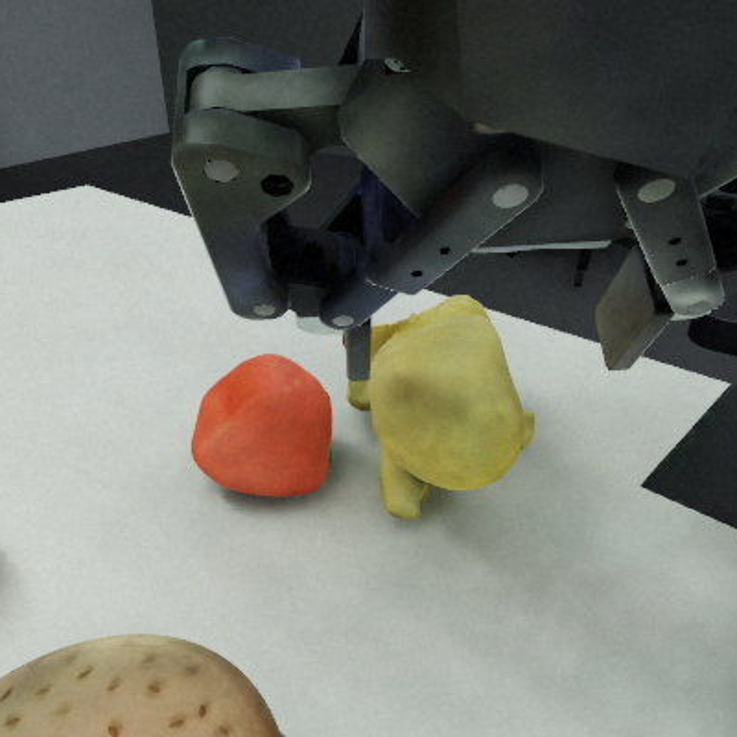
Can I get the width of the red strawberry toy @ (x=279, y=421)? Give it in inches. 2.0 inches.
